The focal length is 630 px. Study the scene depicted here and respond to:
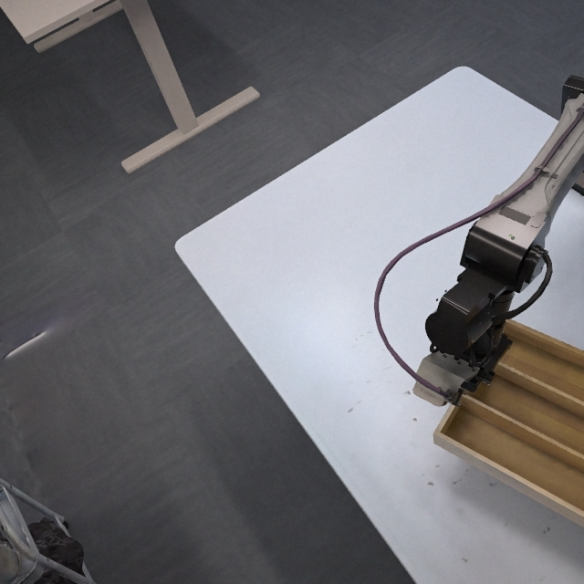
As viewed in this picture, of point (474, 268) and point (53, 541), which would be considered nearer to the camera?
point (474, 268)

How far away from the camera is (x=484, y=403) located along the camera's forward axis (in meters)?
0.874

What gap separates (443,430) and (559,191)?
0.359m

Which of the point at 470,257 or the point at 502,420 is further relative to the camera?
the point at 502,420

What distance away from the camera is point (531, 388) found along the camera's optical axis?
894 mm

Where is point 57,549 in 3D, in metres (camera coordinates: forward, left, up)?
(1.630, 0.603, -0.664)

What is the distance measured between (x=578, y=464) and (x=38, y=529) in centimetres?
142.6

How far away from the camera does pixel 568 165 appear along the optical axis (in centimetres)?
73.0

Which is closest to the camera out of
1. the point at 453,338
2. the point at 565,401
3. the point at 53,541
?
the point at 453,338

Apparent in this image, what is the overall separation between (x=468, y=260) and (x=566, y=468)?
1.045ft

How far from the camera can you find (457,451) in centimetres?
86.2

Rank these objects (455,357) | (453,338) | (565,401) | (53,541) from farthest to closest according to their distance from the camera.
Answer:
(53,541) → (565,401) → (455,357) → (453,338)

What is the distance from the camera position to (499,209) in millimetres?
729

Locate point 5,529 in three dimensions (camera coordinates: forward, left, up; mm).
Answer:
(1402, 636, -527)

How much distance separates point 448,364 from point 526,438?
0.181 meters

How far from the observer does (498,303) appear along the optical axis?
0.756 meters

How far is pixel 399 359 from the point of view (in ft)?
2.423

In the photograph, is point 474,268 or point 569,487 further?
point 569,487

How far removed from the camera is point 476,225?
729 millimetres

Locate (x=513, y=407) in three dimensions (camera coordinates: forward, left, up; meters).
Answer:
(0.897, -0.313, -0.163)

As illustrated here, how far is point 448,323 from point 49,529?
4.684ft

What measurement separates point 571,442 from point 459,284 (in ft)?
1.010

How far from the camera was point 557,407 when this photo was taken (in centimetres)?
88.4
